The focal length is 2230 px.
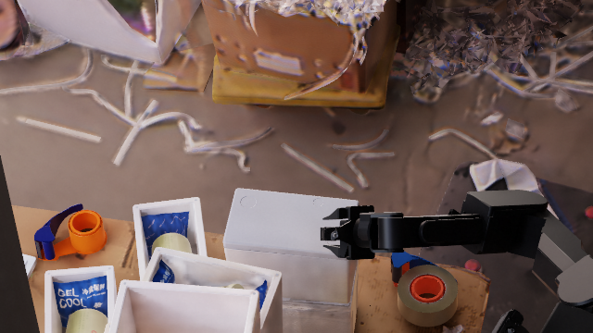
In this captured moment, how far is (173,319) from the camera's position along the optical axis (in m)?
4.112

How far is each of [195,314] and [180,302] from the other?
0.039 meters

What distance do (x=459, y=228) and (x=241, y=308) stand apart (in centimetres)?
45.6

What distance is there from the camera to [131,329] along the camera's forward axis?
4107mm

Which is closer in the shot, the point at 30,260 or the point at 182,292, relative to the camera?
the point at 182,292

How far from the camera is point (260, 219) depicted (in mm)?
4496

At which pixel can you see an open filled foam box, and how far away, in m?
(145, 209), 4.777 m

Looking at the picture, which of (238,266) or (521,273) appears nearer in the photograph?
(238,266)

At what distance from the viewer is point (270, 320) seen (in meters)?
4.234

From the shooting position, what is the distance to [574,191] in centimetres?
565.1

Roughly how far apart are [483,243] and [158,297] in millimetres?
640

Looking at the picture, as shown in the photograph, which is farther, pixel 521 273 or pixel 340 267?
pixel 521 273

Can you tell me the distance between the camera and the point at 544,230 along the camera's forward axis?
13.839 feet

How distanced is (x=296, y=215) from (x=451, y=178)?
1268 millimetres

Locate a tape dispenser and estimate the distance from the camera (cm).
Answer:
[82,218], 491.6 cm

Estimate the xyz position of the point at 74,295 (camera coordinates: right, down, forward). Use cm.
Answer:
(-46.6, 27.1, 467.7)

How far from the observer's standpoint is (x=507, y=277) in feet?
17.997

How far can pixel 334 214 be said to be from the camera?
4236 millimetres

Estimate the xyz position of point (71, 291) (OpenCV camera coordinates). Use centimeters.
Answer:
(-47.2, 26.4, 467.5)
